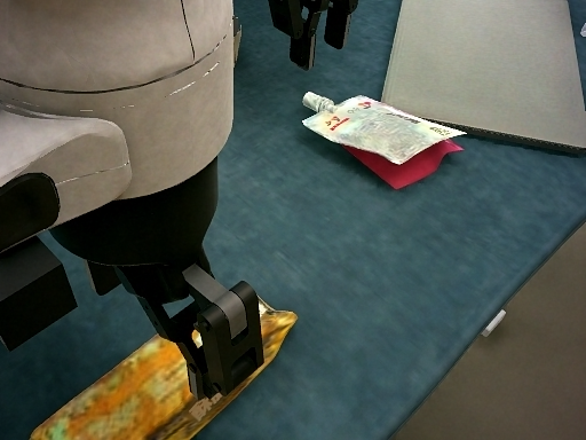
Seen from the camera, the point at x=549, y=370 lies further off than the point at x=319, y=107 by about 0.680 meters.
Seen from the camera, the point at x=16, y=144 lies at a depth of 0.176 meters.
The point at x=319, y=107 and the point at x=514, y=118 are 0.201 meters apart.
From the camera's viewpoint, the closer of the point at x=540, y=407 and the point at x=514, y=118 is the point at x=514, y=118.
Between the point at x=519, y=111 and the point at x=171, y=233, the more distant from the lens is the point at x=519, y=111.
